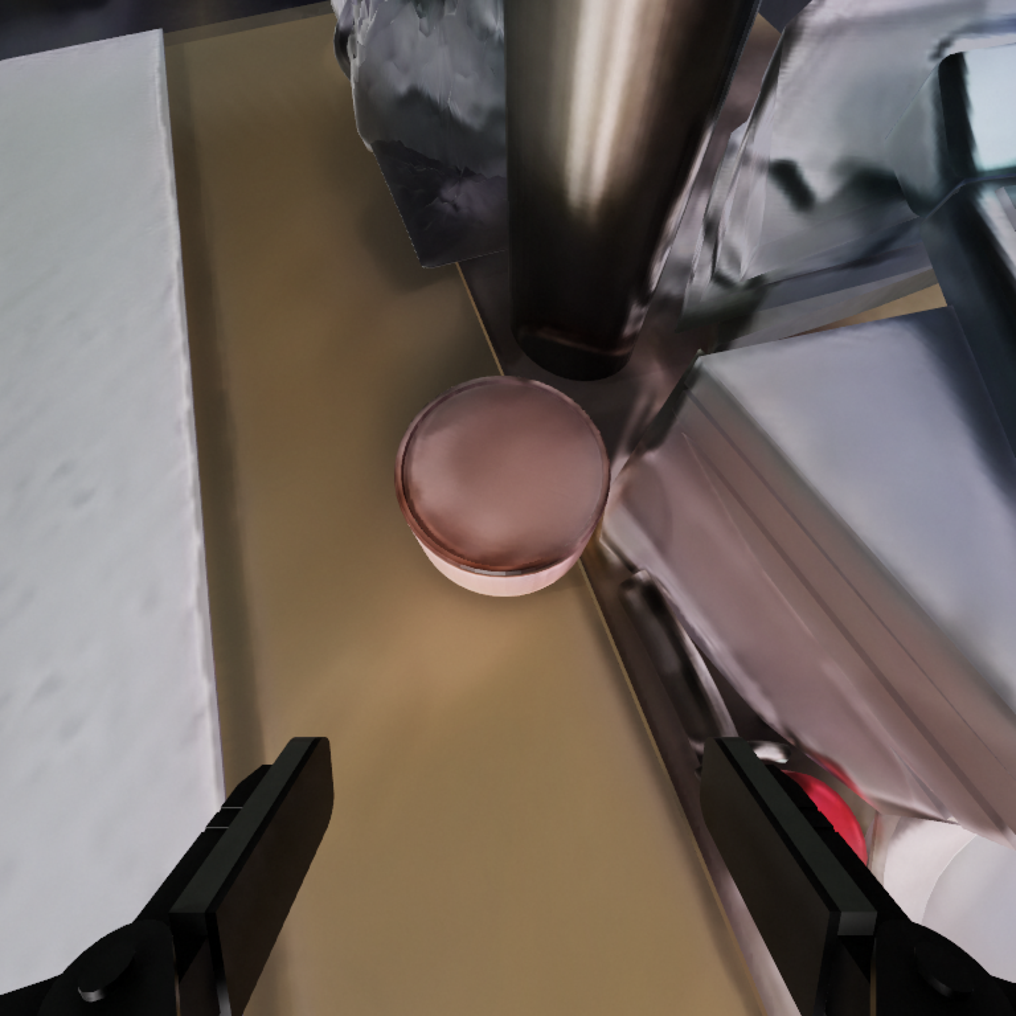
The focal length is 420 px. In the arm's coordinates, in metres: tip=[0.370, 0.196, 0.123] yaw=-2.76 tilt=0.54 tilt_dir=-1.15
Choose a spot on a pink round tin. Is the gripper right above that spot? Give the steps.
Pink round tin: pixel (471, 585)
Going straight down, the gripper lands at: (517, 716)
Error right in the image ≈ -0.019 m
Error up in the image ≈ 0.052 m
Image right, in the arm's axes = (cos(yaw), sin(yaw)) = (cos(-2.76), sin(-2.76)) = (-0.928, -0.372)
Image up, in the arm's axes = (-sin(yaw), cos(yaw)) = (0.372, -0.928)
Move = error right * image right + error up * image up = -0.019 * (-0.928, -0.372) + 0.052 * (0.372, -0.928) = (0.037, -0.041) m
Goal = tip + move = (0.370, 0.196) + (0.037, -0.041) = (0.407, 0.155) m
Length of the move = sqrt(0.037^2 + (-0.041)^2) = 0.055 m
Lined up (within 0.02 m)? 0.055 >= 0.02, so no
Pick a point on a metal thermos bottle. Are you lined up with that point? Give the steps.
Metal thermos bottle: pixel (613, 167)
Going straight down, the gripper lands at: (517, 716)
Error right in the image ≈ 0.034 m
Error up in the image ≈ 0.176 m
Image right, in the arm's axes = (cos(yaw), sin(yaw)) = (cos(-2.76), sin(-2.76)) = (-0.928, -0.372)
Image up, in the arm's axes = (-sin(yaw), cos(yaw)) = (0.372, -0.928)
Move = error right * image right + error up * image up = 0.034 * (-0.928, -0.372) + 0.176 * (0.372, -0.928) = (0.034, -0.176) m
Goal = tip + move = (0.370, 0.196) + (0.034, -0.176) = (0.404, 0.020) m
Length of the move = sqrt(0.034^2 + (-0.176)^2) = 0.179 m
Lined up (within 0.02 m)? 0.179 >= 0.02, so no
